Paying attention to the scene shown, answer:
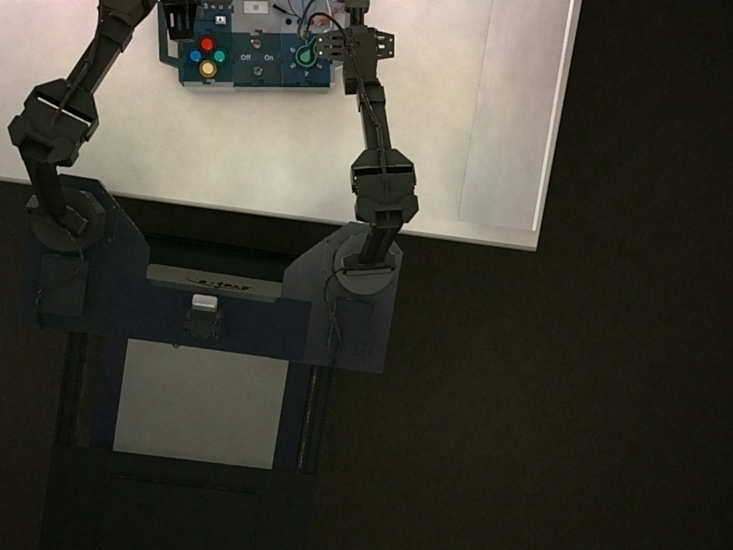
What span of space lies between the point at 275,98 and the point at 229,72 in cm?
12.9

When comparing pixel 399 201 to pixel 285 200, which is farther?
pixel 285 200

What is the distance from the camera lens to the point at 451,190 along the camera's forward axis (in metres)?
1.711

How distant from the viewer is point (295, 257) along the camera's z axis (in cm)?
224.5

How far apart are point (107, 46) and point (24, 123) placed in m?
0.184

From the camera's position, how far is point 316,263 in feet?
5.215

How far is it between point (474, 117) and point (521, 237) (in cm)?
29.5

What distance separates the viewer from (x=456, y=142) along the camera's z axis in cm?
170.1

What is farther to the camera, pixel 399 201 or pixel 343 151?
pixel 343 151

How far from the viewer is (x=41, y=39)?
62.13 inches

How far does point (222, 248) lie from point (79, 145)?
103.6 centimetres

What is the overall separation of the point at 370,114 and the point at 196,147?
1.799ft

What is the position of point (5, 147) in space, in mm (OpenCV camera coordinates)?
(-760, -267, 1591)

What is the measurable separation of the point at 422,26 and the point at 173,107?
1.875ft

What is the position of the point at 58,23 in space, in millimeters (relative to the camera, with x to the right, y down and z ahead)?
(-644, -525, 1579)

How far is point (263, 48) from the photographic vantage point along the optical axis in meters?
1.554

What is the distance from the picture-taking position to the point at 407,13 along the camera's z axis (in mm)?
1660

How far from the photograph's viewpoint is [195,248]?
2.158 meters

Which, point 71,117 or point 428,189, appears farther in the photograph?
point 428,189

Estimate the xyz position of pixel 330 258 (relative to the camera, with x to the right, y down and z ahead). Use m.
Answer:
(-0.076, -0.034, 1.589)

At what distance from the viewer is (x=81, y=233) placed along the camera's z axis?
1.436 m
